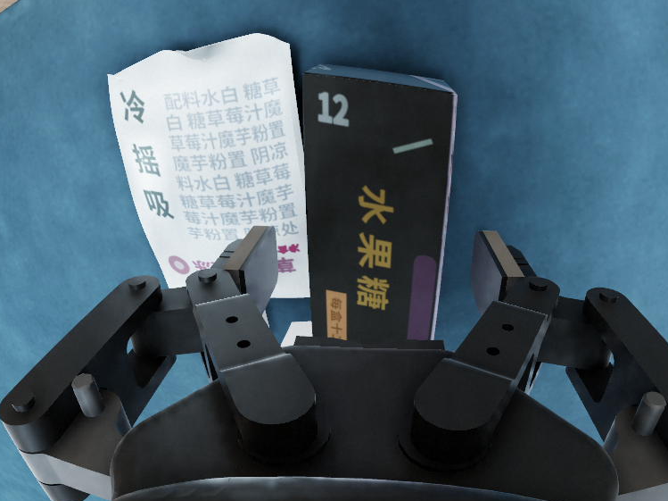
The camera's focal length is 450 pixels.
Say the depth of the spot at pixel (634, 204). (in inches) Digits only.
7.0
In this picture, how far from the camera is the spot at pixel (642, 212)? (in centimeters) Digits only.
17.9
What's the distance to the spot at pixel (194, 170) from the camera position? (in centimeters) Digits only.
17.2
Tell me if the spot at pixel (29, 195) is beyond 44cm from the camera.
Nope
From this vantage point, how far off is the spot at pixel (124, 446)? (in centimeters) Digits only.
6.4
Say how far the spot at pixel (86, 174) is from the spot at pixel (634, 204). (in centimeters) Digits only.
26.8
